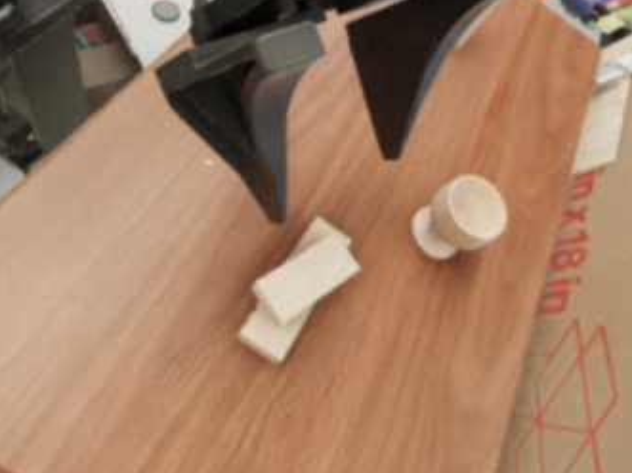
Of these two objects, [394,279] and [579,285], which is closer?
[394,279]

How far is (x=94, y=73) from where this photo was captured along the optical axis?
99.2 centimetres

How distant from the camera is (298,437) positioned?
30.2 cm

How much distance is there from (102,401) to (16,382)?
41mm

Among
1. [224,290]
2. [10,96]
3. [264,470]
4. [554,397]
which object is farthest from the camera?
[10,96]

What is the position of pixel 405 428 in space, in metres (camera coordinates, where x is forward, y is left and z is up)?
(0.322, -0.058, -0.117)

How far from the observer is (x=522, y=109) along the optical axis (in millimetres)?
452

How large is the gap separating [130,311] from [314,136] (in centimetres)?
17.1

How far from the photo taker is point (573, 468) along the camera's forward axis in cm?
30.6

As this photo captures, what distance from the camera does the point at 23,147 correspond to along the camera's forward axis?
41.1cm

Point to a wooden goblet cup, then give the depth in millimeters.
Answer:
(472, 197), 344 millimeters

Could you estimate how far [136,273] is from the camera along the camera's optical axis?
0.30 meters

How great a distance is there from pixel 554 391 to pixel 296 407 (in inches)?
7.13

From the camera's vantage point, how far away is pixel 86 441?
0.894 ft

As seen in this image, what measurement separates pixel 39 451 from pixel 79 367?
3.9 cm

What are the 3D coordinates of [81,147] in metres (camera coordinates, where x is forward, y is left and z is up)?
(0.315, 0.143, 0.057)

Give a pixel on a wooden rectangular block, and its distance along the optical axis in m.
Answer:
[293, 294], 0.296 m

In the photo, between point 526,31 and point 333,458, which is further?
point 526,31

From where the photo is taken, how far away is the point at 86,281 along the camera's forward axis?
0.29 metres
